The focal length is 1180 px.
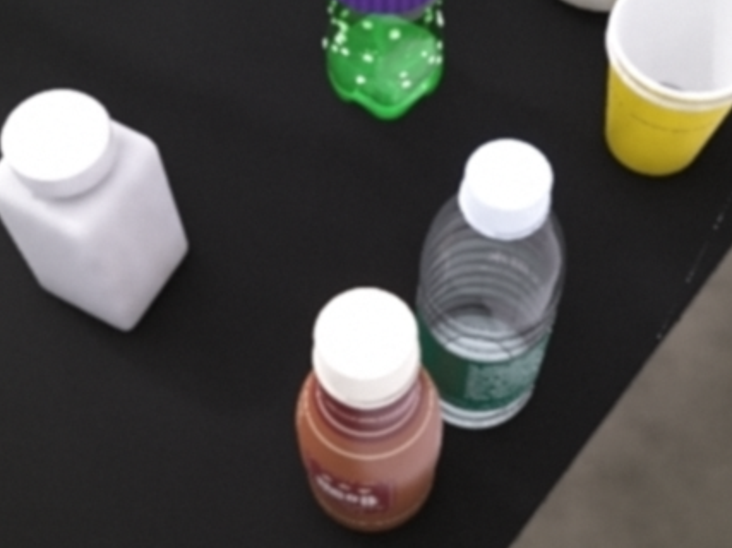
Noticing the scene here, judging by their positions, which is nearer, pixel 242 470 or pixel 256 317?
pixel 242 470

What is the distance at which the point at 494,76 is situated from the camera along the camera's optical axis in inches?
25.81

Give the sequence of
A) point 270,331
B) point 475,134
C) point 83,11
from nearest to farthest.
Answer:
point 270,331, point 475,134, point 83,11

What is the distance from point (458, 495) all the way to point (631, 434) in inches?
33.09

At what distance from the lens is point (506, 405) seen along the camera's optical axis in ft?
1.752

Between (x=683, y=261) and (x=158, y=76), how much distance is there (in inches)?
11.91

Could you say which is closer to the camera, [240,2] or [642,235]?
[642,235]

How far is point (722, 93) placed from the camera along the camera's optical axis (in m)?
0.540

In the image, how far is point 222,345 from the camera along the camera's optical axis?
0.585 m

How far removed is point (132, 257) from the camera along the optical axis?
0.551 m

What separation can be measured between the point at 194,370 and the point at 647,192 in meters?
0.253

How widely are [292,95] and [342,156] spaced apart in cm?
4.9

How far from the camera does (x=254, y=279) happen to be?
1.971 feet

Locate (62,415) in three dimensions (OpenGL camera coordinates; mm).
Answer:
(-146, -68, -569)

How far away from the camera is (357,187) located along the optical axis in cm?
62.4

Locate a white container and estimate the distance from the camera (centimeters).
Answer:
(119, 266), 54.2 centimeters

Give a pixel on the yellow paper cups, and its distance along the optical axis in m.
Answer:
[664, 103], 0.549 m

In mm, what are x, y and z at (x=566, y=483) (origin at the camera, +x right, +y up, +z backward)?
(226, -236, -1318)

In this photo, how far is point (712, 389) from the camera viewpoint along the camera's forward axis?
4.481ft
